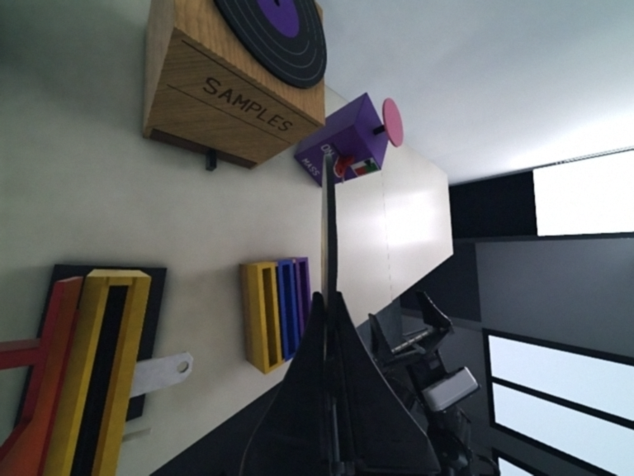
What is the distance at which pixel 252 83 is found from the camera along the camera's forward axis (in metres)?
0.180

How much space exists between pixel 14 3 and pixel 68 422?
1.272ft

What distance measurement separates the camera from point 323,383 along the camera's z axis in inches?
2.83

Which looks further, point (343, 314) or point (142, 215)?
point (142, 215)

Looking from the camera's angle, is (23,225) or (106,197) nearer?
(23,225)

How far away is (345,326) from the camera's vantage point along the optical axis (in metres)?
0.094

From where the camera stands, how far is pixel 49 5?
8.35 inches

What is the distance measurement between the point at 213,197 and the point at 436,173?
156.9 centimetres

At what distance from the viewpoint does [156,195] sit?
269mm

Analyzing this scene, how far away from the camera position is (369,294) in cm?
65.9

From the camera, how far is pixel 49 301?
0.194 m

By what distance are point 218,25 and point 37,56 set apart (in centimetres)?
21.9

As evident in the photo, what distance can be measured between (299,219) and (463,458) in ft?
1.614

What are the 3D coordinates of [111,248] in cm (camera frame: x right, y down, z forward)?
(-24.5, 1.2, 23.5)

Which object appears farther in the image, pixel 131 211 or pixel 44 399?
pixel 131 211

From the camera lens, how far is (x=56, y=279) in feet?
0.650

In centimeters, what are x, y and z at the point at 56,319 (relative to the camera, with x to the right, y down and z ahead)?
(-14.8, 4.6, 11.2)

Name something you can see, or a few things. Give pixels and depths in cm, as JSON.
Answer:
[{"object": "yellow slotted box", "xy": [82, 388], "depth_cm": 14.4}, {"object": "slotted container", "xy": [286, 290], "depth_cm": 35.3}, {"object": "record", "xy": [331, 235], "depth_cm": 8.9}, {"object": "wooden box", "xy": [235, 126], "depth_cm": 24.2}]
